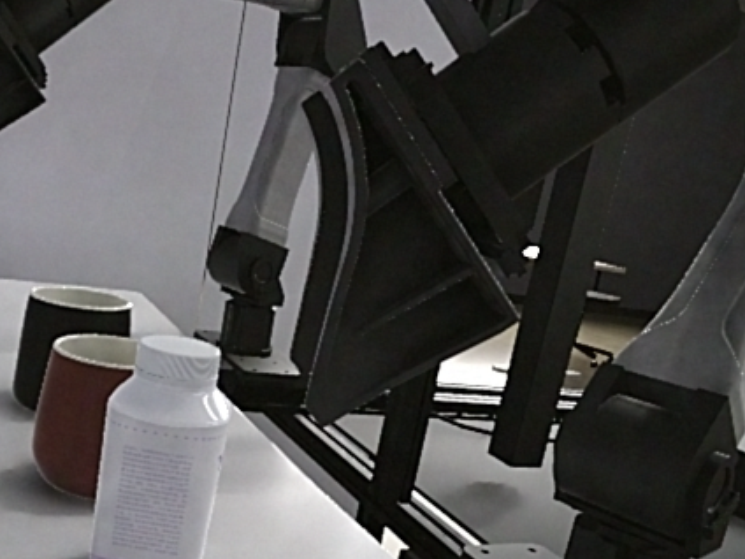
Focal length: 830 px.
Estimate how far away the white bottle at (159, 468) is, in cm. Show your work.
True span ≈ 5.7 cm
Opposite edges: (101, 458), (217, 478)
Span in the image = sqrt((217 - 101)^2 + (478 - 458)^2) = 118 px
Depth = focal length * true span / span in the image = 830 * 5.7 / 118 = 40.1 cm
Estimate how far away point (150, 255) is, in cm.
134.3
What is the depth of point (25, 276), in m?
1.264
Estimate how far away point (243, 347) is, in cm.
99.1
